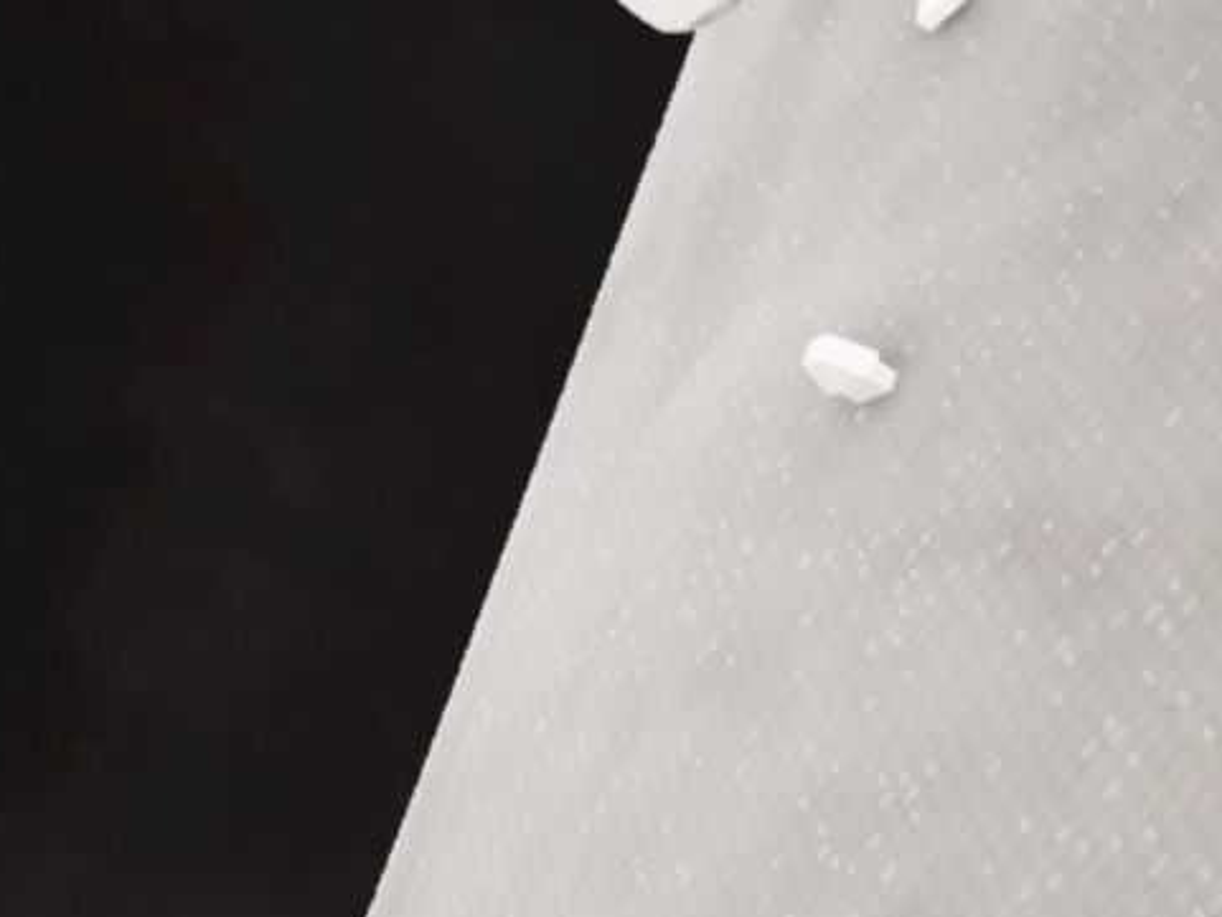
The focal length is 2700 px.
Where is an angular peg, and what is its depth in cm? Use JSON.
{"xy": [832, 369], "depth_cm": 83.6}
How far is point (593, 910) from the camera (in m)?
0.85
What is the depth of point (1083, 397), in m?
0.74
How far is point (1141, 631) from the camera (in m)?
0.66
